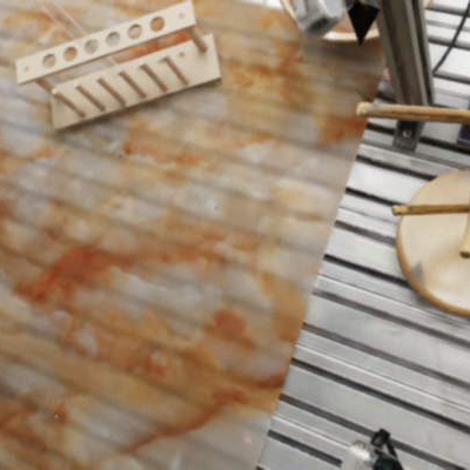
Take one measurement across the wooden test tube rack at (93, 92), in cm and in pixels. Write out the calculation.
Physical size ~ 21.6 cm
Edges: (48, 92), (213, 37)
Size in pixels = sqrt((213 - 48)**2 + (92 - 37)**2) = 174 px
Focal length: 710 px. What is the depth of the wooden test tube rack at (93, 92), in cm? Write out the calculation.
Depth = focal length * physical size / size in pixels = 710 * 21.6 / 174 = 88.1 cm
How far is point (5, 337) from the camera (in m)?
0.877
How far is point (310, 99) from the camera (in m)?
0.842
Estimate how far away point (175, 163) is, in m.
0.871
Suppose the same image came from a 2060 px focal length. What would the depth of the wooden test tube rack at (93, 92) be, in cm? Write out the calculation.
Depth = focal length * physical size / size in pixels = 2060 * 21.6 / 174 = 255.7 cm
